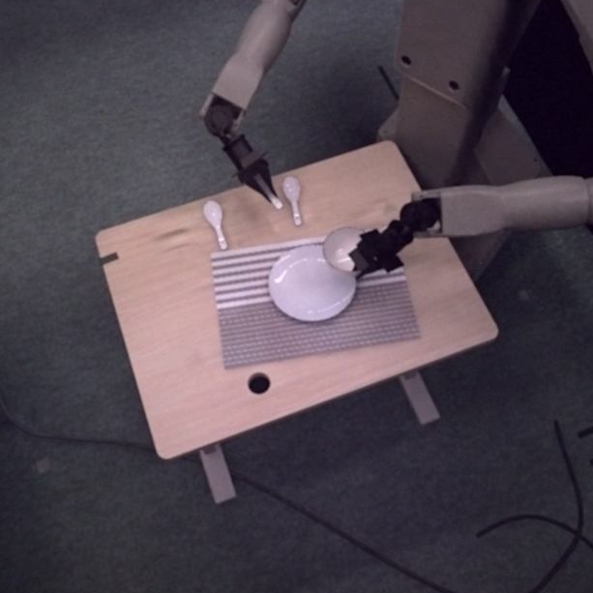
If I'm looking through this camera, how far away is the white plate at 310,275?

164 centimeters or so.

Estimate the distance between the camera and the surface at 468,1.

129 centimeters from the camera.

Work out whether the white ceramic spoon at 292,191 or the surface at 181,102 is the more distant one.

Looks like the surface at 181,102.

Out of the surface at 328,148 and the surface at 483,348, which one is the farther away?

The surface at 328,148 is farther.

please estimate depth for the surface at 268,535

199 centimeters from the camera.

